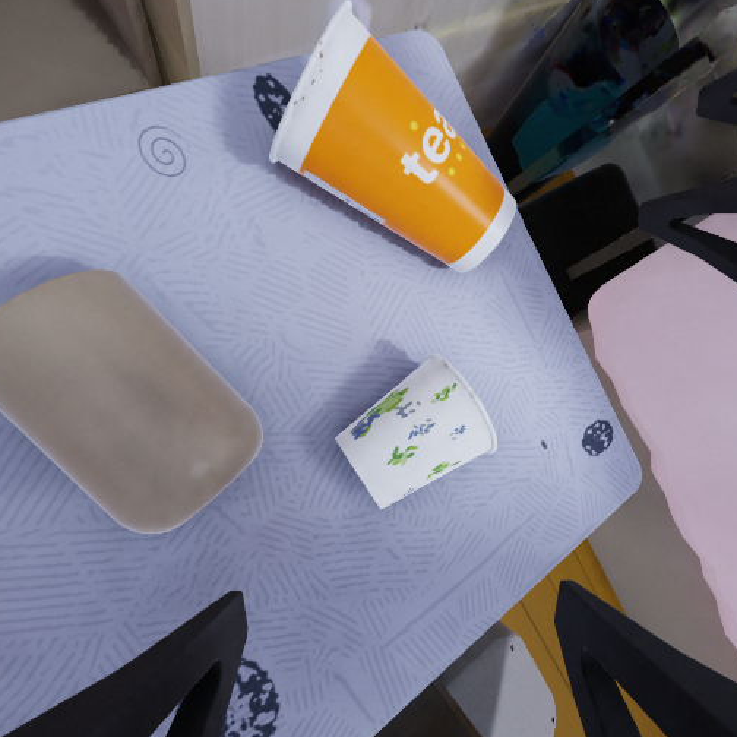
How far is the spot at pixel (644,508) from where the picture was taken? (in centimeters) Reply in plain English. The distance between the lens and the spot at pixel (644,508) is 93.6 centimeters.
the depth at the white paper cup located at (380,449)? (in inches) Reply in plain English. Relative to the camera, the white paper cup located at (380,449) sits at a depth of 8.9 inches.
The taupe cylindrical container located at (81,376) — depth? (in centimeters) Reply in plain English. The camera is separated from the taupe cylindrical container located at (81,376) by 17.3 centimeters.
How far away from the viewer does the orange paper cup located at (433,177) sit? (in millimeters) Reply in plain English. From where the picture was taken, the orange paper cup located at (433,177) is about 239 millimeters away.
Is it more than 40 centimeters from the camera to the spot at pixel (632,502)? Yes
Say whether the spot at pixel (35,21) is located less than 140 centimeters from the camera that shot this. Yes
